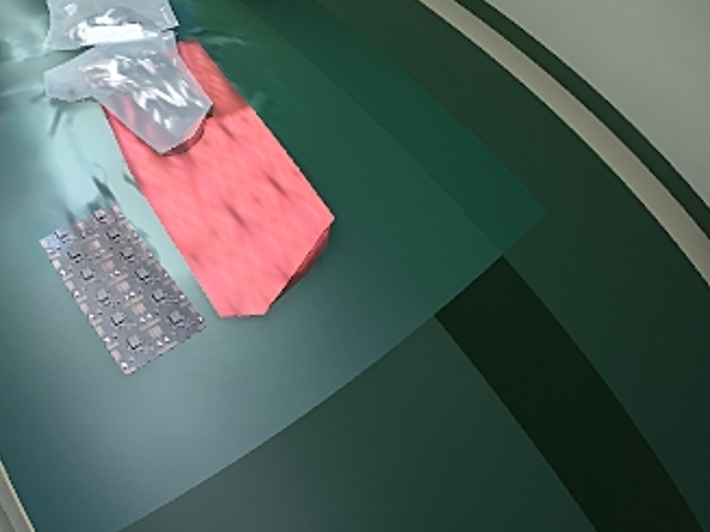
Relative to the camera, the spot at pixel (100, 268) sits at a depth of 350 millimeters.
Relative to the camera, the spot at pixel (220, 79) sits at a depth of 503 millimeters.
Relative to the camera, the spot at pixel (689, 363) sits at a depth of 554 millimeters.
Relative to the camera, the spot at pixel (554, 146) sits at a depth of 693 millimeters.
